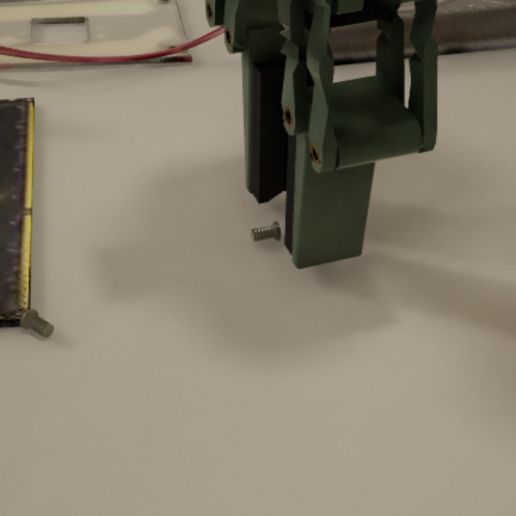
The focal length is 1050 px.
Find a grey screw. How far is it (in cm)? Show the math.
Pixel: (44, 327)
Edge pixels: (23, 314), (49, 336)
Span in the image = √((49 − 23)² + (336 − 314)²) = 34 px
Actual span ≈ 1.0 cm
Distance = focal length × actual span ÷ span in the image = 1050 × 1.0 ÷ 34 = 30.9 cm
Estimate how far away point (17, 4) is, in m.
0.488
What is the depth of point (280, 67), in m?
0.330
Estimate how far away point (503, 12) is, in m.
0.442
